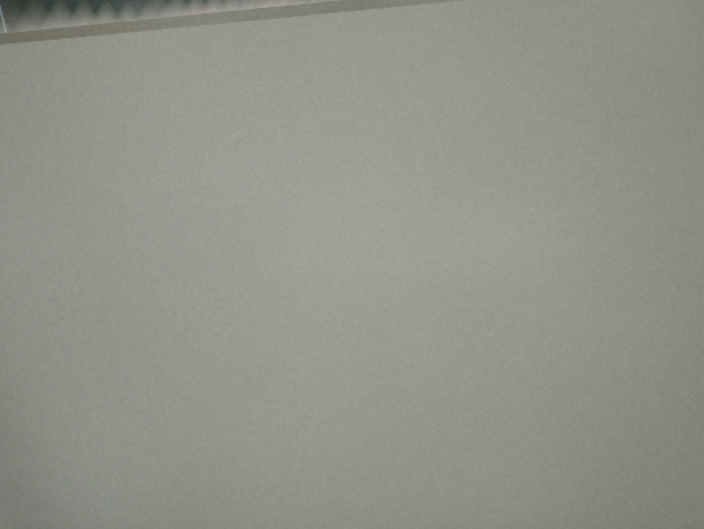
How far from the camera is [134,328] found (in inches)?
39.14

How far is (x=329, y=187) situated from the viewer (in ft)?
2.90

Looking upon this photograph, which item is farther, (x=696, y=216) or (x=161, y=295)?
(x=161, y=295)

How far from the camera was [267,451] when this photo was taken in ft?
3.45

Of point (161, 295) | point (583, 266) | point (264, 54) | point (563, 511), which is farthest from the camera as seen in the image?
point (563, 511)

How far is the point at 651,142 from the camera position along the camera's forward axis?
0.82m

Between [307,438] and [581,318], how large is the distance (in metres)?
0.58

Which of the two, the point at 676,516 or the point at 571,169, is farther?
the point at 676,516

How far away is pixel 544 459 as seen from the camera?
3.302 feet

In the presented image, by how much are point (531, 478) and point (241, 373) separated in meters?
0.61

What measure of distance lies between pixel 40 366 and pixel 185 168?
525 mm

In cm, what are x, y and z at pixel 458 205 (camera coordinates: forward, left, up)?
(87.7, -18.3, 10.1)

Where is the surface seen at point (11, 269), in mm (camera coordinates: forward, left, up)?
(978, 652, -9)

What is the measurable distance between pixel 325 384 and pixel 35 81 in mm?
742

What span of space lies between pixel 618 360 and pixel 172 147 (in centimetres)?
88.4

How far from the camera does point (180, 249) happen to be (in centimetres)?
94.0

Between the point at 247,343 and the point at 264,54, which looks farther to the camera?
the point at 247,343

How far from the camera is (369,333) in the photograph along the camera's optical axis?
0.96 meters

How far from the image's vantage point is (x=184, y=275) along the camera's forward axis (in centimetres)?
95.4

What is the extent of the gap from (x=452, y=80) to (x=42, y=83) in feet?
2.26

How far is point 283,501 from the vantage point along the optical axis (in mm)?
1085

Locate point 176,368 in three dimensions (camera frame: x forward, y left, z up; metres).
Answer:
(1.012, 0.348, -0.205)

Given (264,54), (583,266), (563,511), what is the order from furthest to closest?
(563,511) → (583,266) → (264,54)
